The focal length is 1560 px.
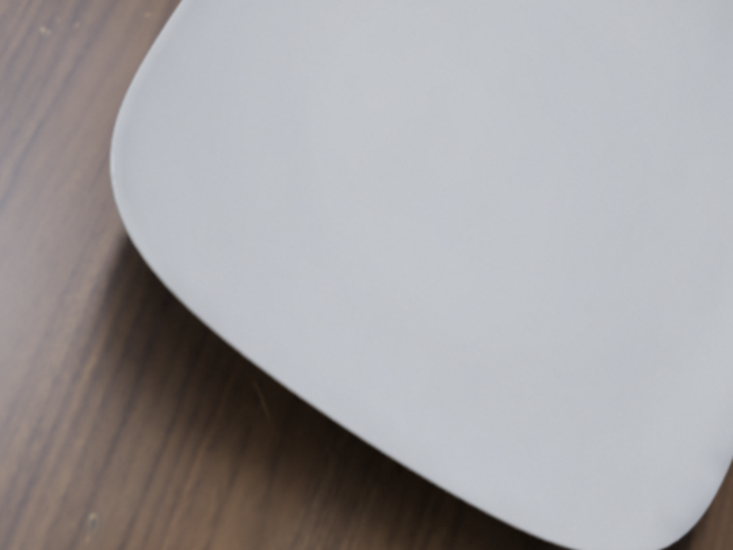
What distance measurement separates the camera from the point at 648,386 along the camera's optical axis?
1.549 feet

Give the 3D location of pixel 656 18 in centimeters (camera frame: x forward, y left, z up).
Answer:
(51.1, -9.5, 8.5)

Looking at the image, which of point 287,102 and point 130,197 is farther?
point 287,102

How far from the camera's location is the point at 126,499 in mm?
454

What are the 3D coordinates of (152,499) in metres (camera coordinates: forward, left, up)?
(0.456, 0.063, -0.066)

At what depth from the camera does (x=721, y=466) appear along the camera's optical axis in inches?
18.14

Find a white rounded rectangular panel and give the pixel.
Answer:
[511, 289]

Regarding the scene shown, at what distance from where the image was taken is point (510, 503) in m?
0.437

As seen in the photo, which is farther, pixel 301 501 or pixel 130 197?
pixel 301 501

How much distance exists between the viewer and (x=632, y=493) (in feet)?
1.479

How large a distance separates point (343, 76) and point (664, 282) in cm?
12.1

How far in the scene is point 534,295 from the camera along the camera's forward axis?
473 millimetres

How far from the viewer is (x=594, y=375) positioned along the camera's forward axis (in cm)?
47.0

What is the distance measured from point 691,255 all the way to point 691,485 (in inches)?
3.10

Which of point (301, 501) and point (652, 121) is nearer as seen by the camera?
point (301, 501)

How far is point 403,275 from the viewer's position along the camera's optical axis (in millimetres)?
458

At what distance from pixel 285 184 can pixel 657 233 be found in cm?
12.6

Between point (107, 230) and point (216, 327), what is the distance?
8.3cm
